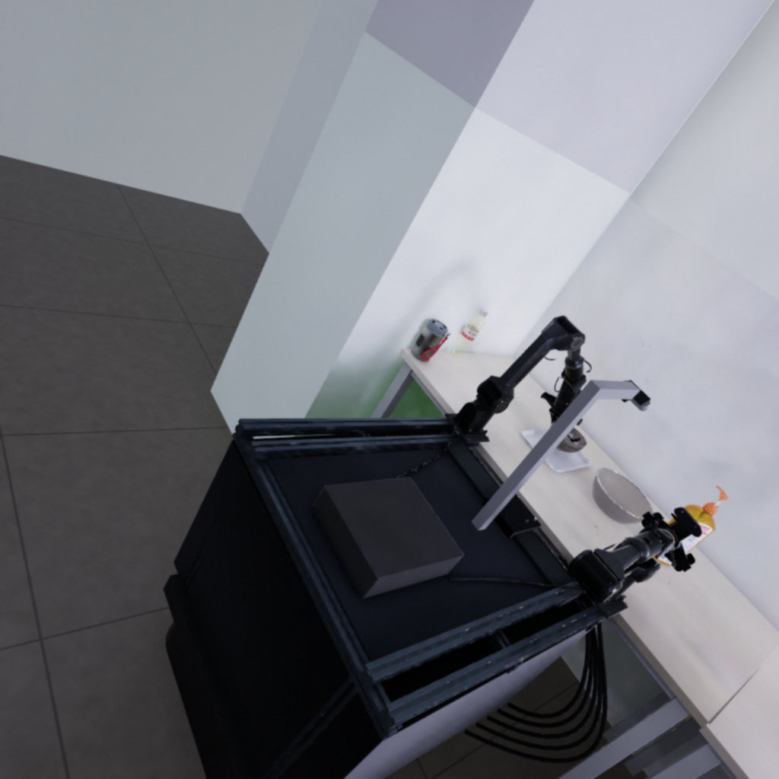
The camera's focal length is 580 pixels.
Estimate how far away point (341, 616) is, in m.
1.077
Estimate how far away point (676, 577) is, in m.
1.788
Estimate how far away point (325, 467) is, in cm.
137.4
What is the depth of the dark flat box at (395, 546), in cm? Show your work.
True size ≈ 24.2 cm
Edge pixels: (360, 482), (415, 583)
Size in the image = √((415 − 360)² + (583 − 482)²) = 115 px
Depth = focal length × true size ÷ size in the image = 580 × 24.2 ÷ 115 = 122.1 cm
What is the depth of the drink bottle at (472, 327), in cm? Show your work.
True size ≈ 22.6 cm
Edge pixels: (453, 358), (485, 309)
Size in the image = √((485 − 453)² + (358 − 309)²) = 59 px
Depth = focal length × true size ÷ size in the image = 580 × 22.6 ÷ 59 = 222.2 cm
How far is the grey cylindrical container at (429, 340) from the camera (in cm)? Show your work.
True size ≈ 15.7 cm
Edge pixels: (417, 358), (442, 323)
Size in the image = √((442 − 417)² + (358 − 323)²) = 43 px
Depth = focal length × true size ÷ size in the image = 580 × 15.7 ÷ 43 = 211.8 cm
